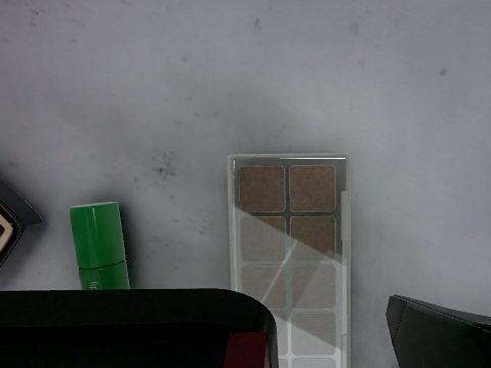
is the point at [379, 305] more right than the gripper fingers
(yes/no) yes
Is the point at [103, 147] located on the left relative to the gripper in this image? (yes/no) yes
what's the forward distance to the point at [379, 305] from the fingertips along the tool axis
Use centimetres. about 2.2 cm
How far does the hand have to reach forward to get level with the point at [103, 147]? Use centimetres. about 5.8 cm
